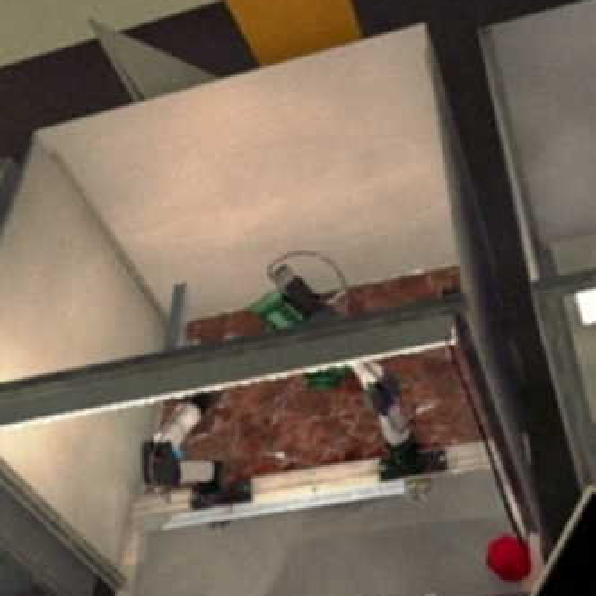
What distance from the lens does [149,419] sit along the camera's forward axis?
3.31 metres

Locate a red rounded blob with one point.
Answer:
[501, 560]

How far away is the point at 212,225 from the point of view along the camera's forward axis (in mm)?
3198

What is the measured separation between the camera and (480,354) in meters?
1.98

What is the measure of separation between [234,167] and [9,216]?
2.393 feet

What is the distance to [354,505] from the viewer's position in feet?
9.14

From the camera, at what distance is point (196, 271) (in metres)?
3.38

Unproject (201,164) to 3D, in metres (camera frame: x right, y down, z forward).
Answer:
(-0.308, -0.429, 2.993)

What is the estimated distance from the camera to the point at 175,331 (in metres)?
2.04

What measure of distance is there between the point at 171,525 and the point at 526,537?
107.9 centimetres

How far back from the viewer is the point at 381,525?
8.913 feet

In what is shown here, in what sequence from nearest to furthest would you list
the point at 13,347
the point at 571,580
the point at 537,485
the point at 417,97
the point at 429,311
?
the point at 429,311 → the point at 571,580 → the point at 13,347 → the point at 417,97 → the point at 537,485

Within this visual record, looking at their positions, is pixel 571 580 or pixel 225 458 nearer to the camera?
pixel 571 580

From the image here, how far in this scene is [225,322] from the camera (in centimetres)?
344.7

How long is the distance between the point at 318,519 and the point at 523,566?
62.5cm

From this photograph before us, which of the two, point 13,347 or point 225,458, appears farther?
point 225,458

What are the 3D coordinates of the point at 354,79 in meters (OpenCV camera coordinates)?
(0.166, -0.641, 2.733)

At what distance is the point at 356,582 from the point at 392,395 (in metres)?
0.54
